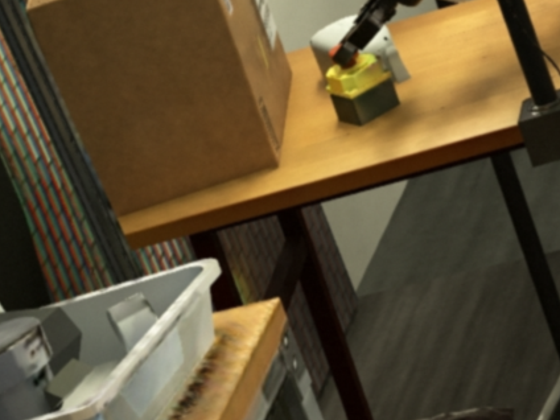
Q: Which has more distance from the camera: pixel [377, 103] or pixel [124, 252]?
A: Probably pixel [377, 103].
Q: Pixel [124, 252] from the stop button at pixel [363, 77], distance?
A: roughly 0.7 m
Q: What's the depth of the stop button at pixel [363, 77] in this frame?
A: Roughly 4.5 m.
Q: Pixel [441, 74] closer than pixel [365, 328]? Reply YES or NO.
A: YES
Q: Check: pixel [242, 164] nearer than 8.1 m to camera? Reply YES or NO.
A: YES
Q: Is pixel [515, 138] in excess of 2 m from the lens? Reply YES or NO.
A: YES
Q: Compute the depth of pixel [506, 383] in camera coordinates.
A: 5.8 m, roughly.
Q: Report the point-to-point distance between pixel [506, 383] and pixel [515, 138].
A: Estimated: 1.5 m.
